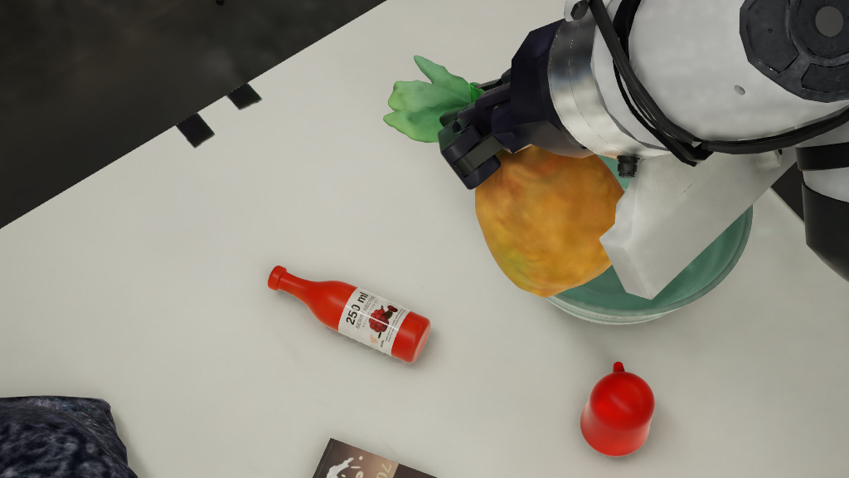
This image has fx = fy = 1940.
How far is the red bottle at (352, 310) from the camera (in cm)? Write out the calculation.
True size ≈ 11.2 cm
Edges: (269, 274), (425, 343)
Apparent size = √((425 - 269)² + (343 - 274)²) = 171 px
Distance = focal length · true size / apparent size = 1940 · 11.2 / 171 = 127.1 cm
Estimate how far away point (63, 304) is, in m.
1.28
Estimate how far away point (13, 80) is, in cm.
227.7
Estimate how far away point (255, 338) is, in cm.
127.2
